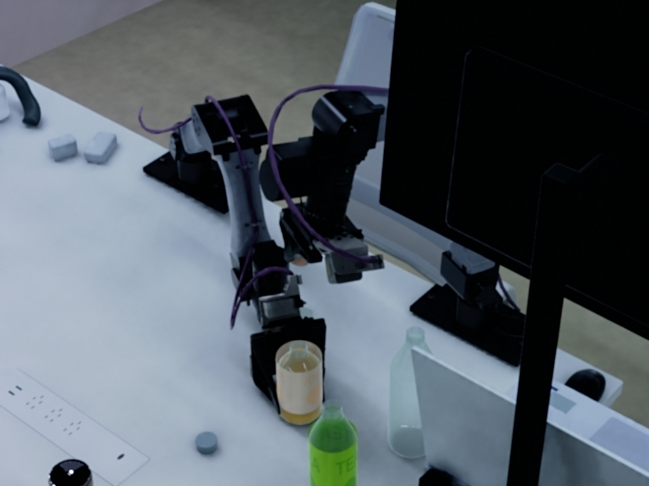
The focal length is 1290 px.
Operator: Now find how far the green drink bottle at column 335, row 458 is from the small rounded block at column 103, row 142.
Robot: 1.02 meters
Operator: Along the viewing direction, how far away is the green drink bottle at column 335, row 458?
Robot: 1.67 meters
Operator: Which is farther away in this picture, the flat white strip at column 19, row 399 or the neck band at column 30, row 121?
Robot: the neck band
Operator: What's the as-the-crow-flies distance from the point at column 293, row 321 to the point at column 163, row 457?
Robot: 0.27 meters
Operator: How far back from the lens is the small rounded block at column 103, row 142?
Robot: 2.46 meters
